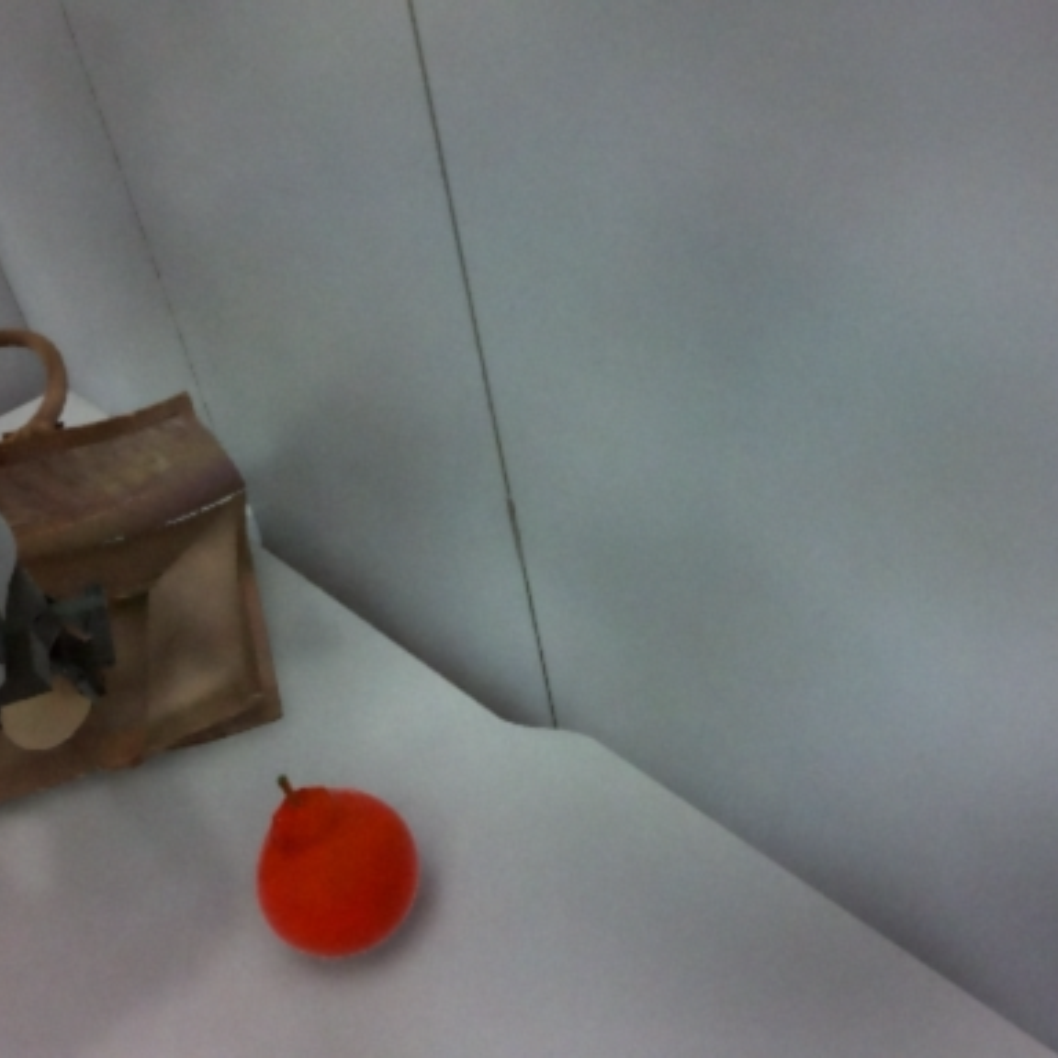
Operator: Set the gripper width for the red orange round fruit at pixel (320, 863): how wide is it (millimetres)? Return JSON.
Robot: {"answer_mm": 83}
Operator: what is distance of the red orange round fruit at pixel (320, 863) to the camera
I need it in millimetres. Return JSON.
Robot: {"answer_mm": 575}
